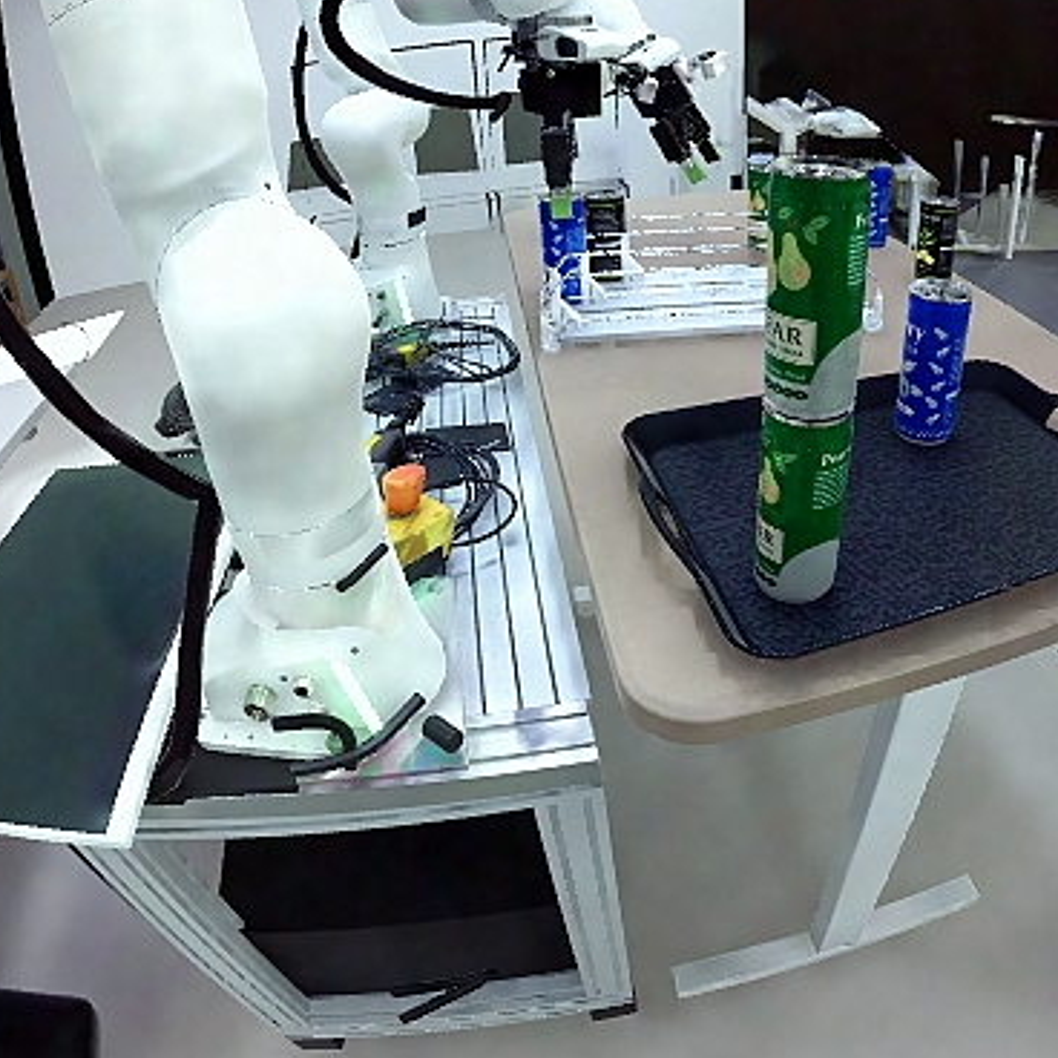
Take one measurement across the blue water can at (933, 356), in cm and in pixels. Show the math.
True size ≈ 13.9 cm
Opposite edges: (923, 445), (942, 279)
Apparent size = √((942 − 923)² + (445 − 279)²) = 167 px
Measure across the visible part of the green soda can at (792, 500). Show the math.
True size ≈ 5.0 cm
Opposite edges: (759, 499), (844, 503)
Apparent size = √((844 − 759)² + (503 − 499)²) = 85 px
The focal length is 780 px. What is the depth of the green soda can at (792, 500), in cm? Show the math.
Distance = focal length × true size ÷ apparent size = 780 × 5.0 ÷ 85 = 45.9 cm
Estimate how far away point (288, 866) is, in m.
0.771
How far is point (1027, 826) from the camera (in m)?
1.180
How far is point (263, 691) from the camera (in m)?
0.496
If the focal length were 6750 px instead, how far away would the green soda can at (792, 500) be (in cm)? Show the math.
Distance = focal length × true size ÷ apparent size = 6750 × 5.0 ÷ 85 = 397.1 cm
